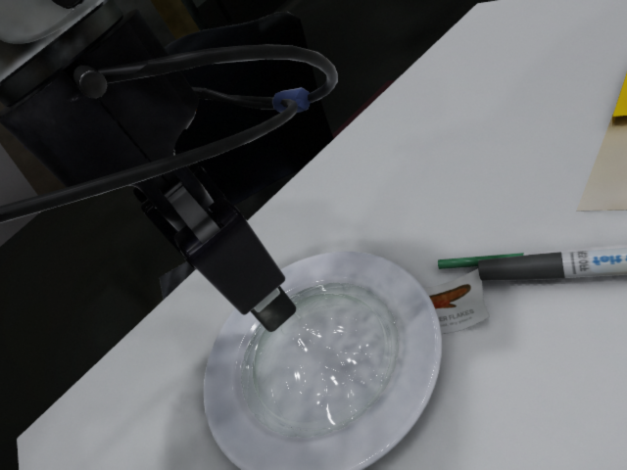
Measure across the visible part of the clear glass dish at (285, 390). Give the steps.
Actual span ≈ 12.0 cm
Opposite edges: (256, 418), (384, 302)
Span in the image = √((384 - 256)² + (418 - 302)²) = 173 px
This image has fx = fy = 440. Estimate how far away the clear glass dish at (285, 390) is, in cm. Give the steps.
Distance from the camera = focal length · actual span / span in the image = 440 · 12.0 / 173 = 30.5 cm
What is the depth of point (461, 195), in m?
0.364
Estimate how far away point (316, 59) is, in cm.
16.3
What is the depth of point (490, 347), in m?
0.268
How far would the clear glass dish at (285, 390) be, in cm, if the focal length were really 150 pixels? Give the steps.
Distance from the camera = focal length · actual span / span in the image = 150 · 12.0 / 173 = 10.4 cm
